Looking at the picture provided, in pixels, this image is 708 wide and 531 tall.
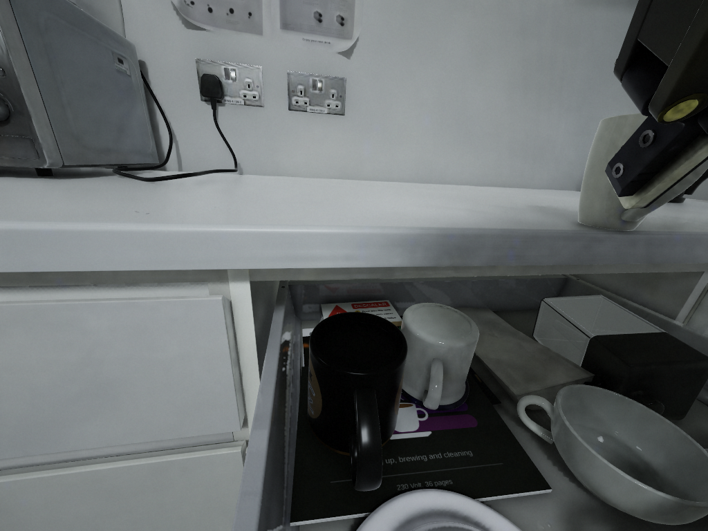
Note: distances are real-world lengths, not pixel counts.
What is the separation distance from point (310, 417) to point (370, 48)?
794 mm

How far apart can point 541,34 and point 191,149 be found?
0.974 m

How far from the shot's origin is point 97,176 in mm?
452

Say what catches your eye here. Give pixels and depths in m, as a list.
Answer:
- black mug (349, 376): 0.192 m
- closed white drawer (144, 373): 0.229 m
- white teacup (655, 483): 0.216 m
- white mug (435, 348): 0.250 m

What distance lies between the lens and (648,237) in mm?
266

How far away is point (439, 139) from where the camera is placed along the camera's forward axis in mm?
750

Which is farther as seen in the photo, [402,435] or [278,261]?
[402,435]

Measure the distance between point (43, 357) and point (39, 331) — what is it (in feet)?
0.082

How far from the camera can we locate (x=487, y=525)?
0.596 feet

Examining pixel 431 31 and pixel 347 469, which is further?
pixel 431 31

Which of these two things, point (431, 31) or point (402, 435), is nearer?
point (402, 435)

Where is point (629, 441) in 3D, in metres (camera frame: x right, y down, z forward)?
(0.255, 0.163, 0.239)

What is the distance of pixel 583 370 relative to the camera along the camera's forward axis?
302mm

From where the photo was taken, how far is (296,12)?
1.940 ft

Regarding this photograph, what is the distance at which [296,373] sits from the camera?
309 millimetres

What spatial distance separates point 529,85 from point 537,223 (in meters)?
0.729

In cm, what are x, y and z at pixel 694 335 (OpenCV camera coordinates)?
(43.7, 9.0, 33.1)

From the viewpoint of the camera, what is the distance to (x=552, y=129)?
798 mm
